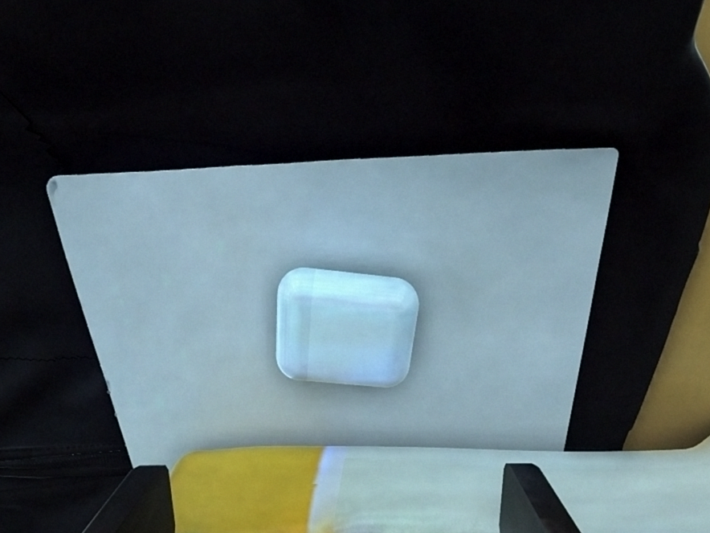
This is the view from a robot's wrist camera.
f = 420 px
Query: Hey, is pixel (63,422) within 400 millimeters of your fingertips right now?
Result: yes
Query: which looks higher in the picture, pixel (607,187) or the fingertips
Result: pixel (607,187)
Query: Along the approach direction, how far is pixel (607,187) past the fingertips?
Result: around 6.4 centimeters
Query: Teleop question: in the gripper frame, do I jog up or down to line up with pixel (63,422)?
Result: down
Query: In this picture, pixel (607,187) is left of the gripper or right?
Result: right
